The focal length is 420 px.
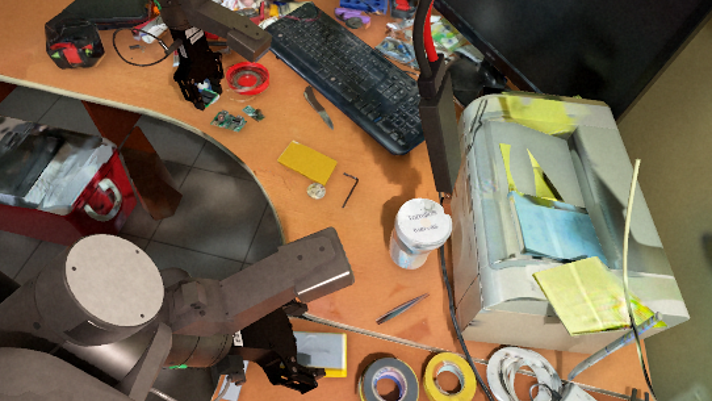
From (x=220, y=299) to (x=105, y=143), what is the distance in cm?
112.2

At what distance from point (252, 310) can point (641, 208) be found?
1.663 feet

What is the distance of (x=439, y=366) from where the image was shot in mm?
539

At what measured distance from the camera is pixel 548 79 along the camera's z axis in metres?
0.741

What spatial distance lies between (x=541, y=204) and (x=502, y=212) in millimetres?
54

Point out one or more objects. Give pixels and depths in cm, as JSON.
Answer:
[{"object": "larger green circuit board", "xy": [234, 124], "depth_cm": 77.6}, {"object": "yellow tape roll", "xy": [469, 385], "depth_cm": 52.9}, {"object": "yellow sticky note", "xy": [585, 303], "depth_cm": 45.4}, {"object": "black keyboard", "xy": [381, 101], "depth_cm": 82.5}]

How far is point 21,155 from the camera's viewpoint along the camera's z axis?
1.106m

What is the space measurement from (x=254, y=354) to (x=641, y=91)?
63.0cm

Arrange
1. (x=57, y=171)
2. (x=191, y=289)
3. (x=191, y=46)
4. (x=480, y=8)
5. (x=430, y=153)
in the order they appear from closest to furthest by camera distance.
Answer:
(x=191, y=289) → (x=430, y=153) → (x=191, y=46) → (x=480, y=8) → (x=57, y=171)

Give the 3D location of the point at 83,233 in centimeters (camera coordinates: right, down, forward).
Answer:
(-80.5, 9.7, 121.7)

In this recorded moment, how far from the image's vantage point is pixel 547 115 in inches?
24.71

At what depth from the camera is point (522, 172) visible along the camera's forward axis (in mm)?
573

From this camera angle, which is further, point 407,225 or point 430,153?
point 407,225

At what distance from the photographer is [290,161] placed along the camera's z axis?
744 mm

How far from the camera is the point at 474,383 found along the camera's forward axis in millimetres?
531

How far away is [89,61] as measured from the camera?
823 millimetres

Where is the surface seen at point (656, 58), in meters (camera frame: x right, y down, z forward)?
(0.409, -0.193, 0.575)

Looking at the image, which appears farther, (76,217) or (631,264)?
(76,217)
